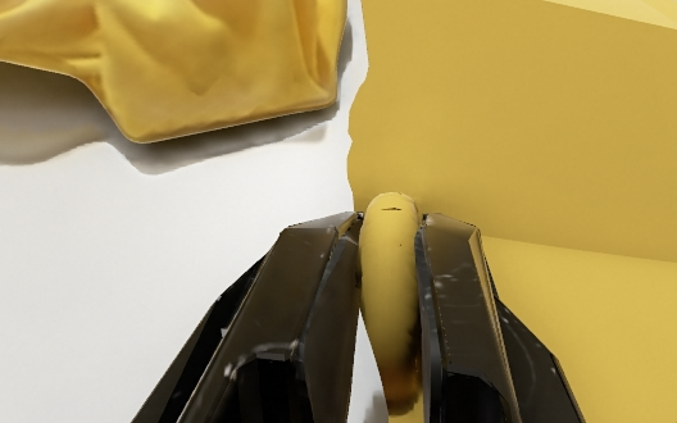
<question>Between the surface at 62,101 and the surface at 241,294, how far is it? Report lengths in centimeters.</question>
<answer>about 13 cm</answer>
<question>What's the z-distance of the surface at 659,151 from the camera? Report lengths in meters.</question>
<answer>about 0.11 m</answer>
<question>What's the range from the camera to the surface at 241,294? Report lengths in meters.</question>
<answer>about 0.07 m</answer>
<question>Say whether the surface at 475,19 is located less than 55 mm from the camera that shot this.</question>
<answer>nope</answer>
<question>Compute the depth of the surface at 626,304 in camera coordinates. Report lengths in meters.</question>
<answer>about 0.10 m</answer>
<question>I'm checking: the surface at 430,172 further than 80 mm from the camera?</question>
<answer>yep</answer>
